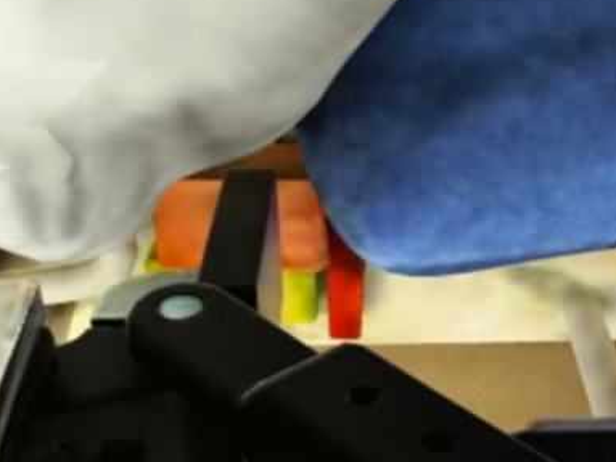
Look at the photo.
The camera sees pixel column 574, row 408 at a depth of 24.7 cm.
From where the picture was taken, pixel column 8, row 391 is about 10.4 cm away.
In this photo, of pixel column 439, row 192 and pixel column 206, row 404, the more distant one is pixel column 439, row 192.
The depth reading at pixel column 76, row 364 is 12.0 cm.
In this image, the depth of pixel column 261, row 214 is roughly 14.4 cm.
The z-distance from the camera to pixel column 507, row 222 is 16.2 cm.
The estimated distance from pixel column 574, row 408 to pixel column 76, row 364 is 15.5 cm.
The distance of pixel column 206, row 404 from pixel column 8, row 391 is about 1.8 cm.
